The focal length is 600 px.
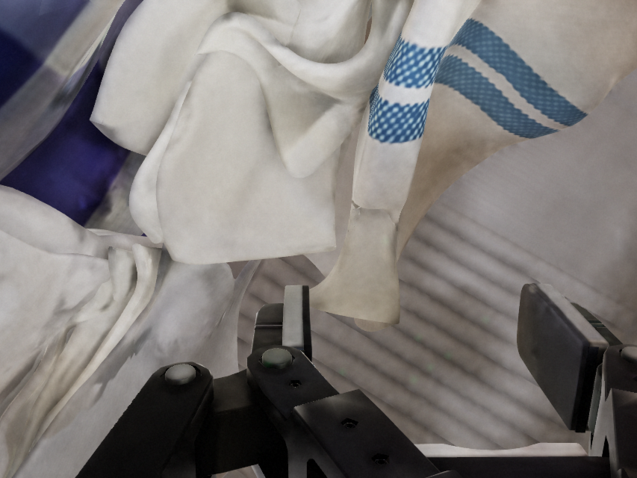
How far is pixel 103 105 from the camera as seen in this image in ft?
0.45

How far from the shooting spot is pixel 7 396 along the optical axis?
16.1cm

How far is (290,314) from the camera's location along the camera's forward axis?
0.14 m

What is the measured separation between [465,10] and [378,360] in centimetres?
19.9

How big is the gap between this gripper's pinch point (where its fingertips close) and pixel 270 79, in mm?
82

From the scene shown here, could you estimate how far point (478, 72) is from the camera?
0.709ft

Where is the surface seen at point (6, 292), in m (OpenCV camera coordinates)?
(-0.063, 0.011, 0.120)

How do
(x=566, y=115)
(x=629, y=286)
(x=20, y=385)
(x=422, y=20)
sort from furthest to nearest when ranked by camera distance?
(x=629, y=286) > (x=566, y=115) > (x=20, y=385) > (x=422, y=20)

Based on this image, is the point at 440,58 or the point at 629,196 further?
the point at 629,196

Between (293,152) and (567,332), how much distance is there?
0.317ft

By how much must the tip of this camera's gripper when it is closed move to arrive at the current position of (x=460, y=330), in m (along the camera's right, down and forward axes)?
(0.046, 0.025, 0.135)

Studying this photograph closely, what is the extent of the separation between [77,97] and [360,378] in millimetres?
212

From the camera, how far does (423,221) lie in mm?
314

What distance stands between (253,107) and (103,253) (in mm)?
68

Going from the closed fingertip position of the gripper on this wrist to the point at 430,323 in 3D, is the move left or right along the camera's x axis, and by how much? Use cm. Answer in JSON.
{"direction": "right", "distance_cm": 3.2}

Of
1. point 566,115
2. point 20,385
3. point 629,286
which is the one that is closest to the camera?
point 20,385

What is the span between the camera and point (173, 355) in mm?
194

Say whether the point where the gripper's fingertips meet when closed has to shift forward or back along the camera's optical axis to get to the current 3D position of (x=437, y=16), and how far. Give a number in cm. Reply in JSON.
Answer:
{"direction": "back", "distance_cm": 3.0}

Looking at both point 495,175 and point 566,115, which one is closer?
point 566,115

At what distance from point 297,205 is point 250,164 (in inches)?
0.79

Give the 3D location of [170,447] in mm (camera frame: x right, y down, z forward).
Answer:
(-23, 33, 94)

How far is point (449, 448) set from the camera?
97 mm

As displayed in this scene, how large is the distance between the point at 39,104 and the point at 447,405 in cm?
25.0

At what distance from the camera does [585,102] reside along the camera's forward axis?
227 mm

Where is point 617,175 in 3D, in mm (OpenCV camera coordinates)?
(153, -33, 311)

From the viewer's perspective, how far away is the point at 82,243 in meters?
0.14

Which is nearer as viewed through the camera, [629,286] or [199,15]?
[199,15]
